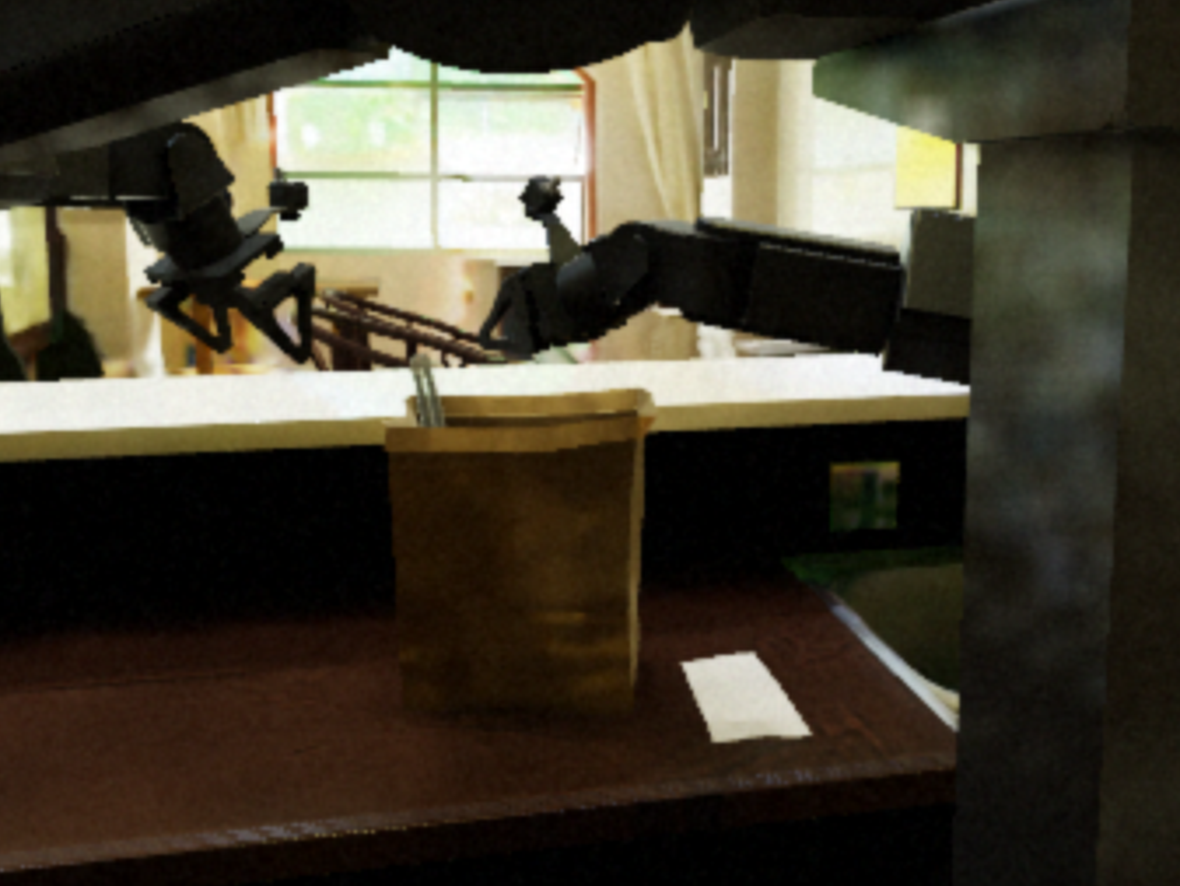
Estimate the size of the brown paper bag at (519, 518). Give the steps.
Real size ~ 28.5 cm
Edge pixels: (519, 395), (519, 714)
Size in the image = 714 - 395 = 319 px
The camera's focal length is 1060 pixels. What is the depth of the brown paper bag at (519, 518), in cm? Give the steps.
Depth = focal length * real size / size in the image = 1060 * 28.5 / 319 = 94.7 cm
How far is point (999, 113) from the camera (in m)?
0.30
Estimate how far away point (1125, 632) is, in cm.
27.3
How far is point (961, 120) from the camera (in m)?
0.32
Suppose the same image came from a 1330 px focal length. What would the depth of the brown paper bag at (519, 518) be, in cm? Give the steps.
Depth = focal length * real size / size in the image = 1330 * 28.5 / 319 = 118.8 cm
